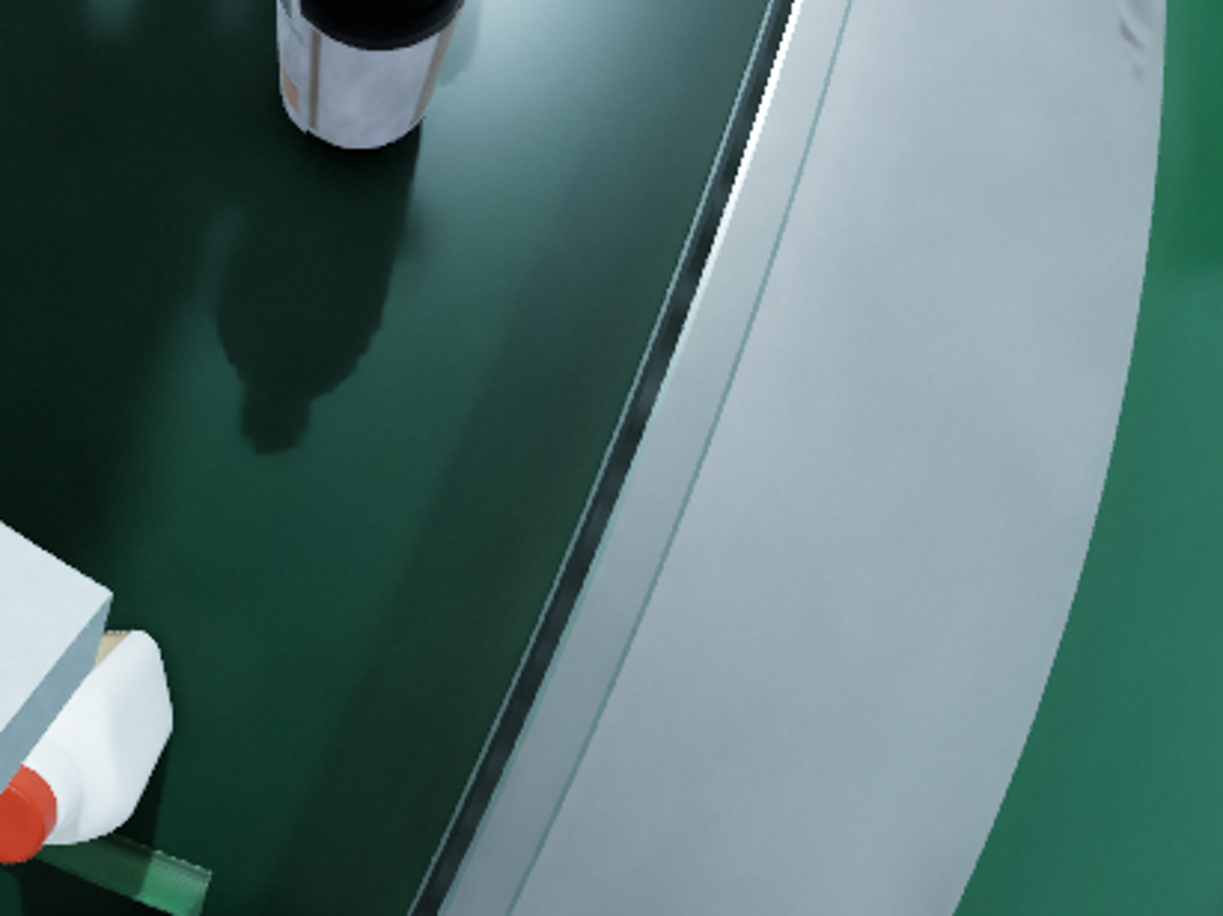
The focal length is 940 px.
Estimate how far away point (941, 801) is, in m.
0.459
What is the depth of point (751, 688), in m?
0.446
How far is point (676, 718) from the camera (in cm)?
43.5
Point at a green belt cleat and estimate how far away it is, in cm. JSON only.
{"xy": [162, 875], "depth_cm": 38.0}
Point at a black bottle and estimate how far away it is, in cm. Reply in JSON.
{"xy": [385, 63], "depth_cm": 34.4}
